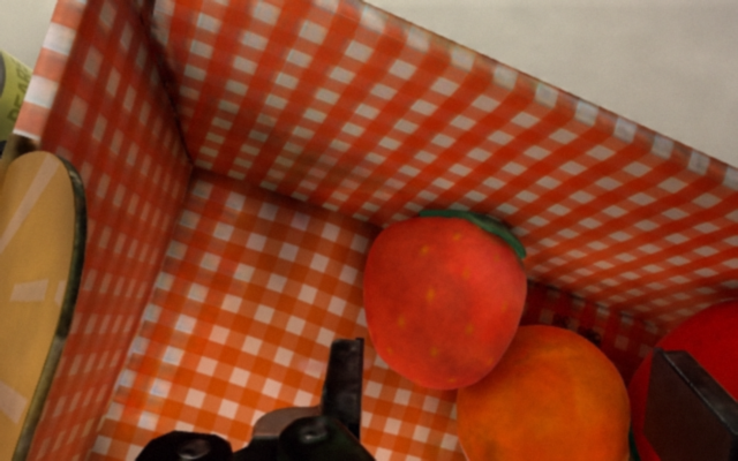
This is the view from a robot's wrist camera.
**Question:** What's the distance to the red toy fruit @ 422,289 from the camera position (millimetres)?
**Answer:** 199

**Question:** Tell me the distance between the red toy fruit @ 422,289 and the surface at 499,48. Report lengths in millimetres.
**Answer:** 161

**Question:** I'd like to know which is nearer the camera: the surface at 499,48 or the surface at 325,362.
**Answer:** surface at 325,362

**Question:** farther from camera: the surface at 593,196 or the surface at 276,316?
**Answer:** surface at 276,316

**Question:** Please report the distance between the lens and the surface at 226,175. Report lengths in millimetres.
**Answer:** 231

